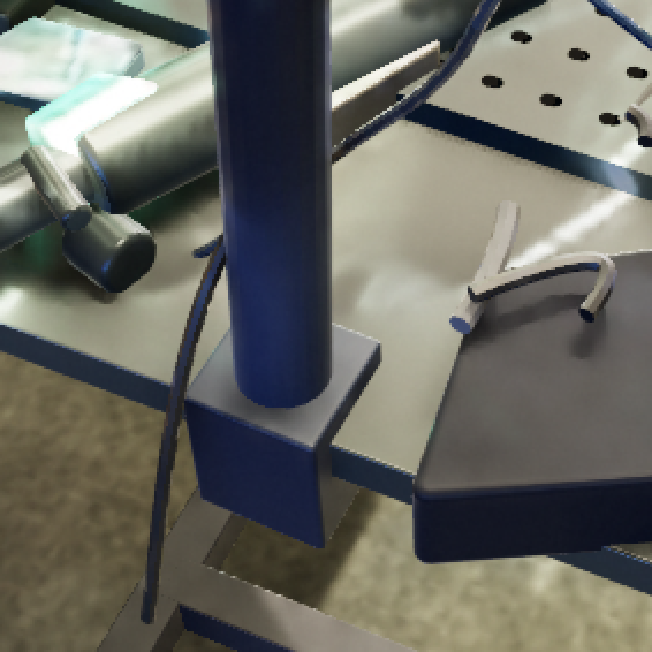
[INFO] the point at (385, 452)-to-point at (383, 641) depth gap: 81.7 cm
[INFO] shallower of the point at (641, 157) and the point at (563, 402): the point at (563, 402)
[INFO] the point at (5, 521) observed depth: 165.6 cm
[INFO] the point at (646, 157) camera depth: 66.5 cm
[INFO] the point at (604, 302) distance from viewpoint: 57.4 cm
